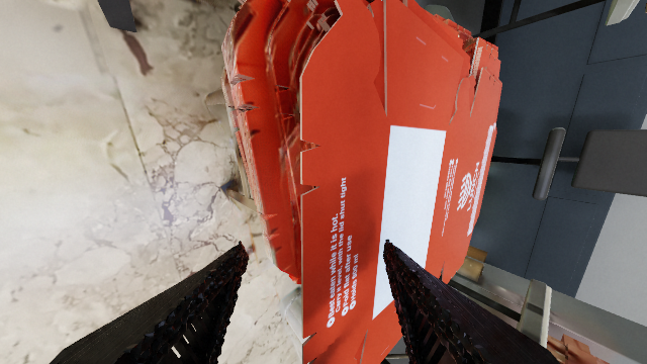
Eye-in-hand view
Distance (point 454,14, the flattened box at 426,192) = 1841 mm.
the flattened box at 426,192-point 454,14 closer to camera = The flattened box at 426,192.
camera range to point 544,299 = 512 mm.
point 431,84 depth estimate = 155 mm.
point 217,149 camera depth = 575 mm.
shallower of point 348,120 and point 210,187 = Point 348,120.
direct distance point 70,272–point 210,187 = 336 mm.
